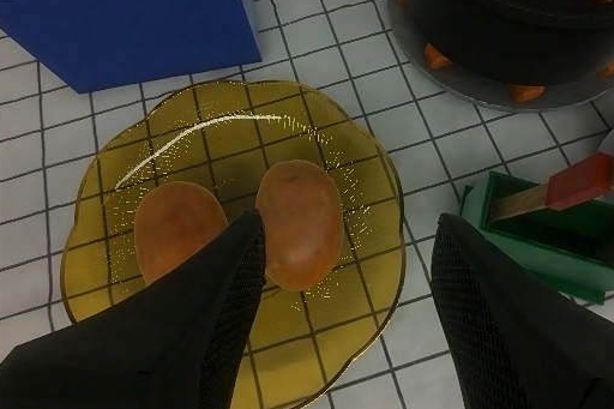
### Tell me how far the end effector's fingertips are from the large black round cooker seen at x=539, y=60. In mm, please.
I estimate 260 mm.

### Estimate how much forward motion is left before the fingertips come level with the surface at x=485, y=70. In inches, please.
Around 9.6 in to go.

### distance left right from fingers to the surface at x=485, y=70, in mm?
About 111 mm to the right, I think.

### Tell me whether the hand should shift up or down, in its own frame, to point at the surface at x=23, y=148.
It's down.

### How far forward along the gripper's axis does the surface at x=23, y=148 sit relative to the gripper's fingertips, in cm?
22.7 cm forward.

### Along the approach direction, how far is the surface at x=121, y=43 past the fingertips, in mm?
236 mm along the approach axis.

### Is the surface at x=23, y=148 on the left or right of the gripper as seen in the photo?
My answer: left.

